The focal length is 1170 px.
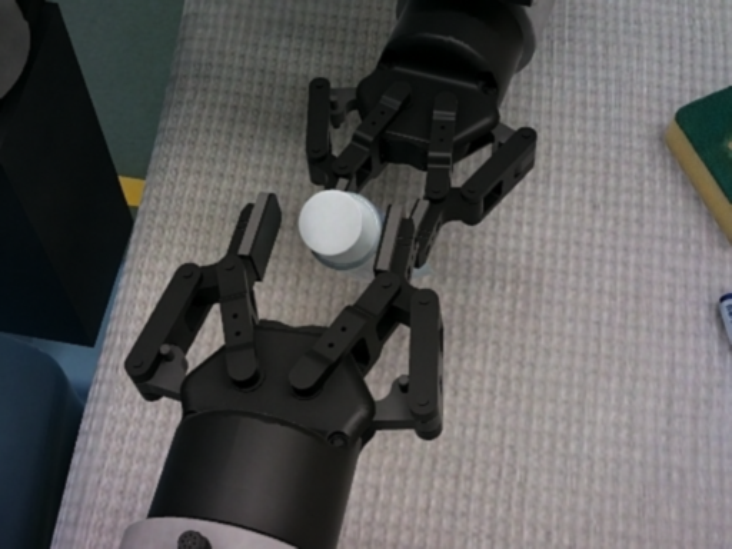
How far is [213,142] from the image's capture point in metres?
0.814

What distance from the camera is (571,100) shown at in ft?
2.745

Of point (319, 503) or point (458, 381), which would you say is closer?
point (319, 503)

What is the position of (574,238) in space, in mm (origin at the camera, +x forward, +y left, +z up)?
(786, -139, 24)

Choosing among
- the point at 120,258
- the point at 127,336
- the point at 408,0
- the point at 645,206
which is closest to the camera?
the point at 408,0

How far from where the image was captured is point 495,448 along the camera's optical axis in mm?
718

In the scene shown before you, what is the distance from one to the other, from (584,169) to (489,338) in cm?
14.6

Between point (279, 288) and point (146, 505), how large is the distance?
0.536 feet

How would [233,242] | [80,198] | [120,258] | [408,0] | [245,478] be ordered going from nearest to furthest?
[245,478] → [233,242] → [408,0] → [80,198] → [120,258]

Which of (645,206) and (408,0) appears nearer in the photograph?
(408,0)

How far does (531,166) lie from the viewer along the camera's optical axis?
2.128ft

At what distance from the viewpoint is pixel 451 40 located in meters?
0.644

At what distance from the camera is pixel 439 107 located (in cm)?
63.9

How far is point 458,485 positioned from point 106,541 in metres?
0.211

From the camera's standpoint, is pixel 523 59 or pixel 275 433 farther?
pixel 523 59

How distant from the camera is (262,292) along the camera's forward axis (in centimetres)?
76.4

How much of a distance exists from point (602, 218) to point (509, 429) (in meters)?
0.167

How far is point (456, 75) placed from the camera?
659 millimetres

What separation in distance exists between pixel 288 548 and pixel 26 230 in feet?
1.858

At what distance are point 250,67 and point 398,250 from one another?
368 millimetres

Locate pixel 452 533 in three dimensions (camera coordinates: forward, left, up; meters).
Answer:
(0.694, -0.051, -0.154)

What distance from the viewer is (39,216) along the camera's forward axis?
0.918 m

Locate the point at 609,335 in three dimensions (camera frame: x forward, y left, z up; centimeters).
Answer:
(75.3, -15.7, -3.9)
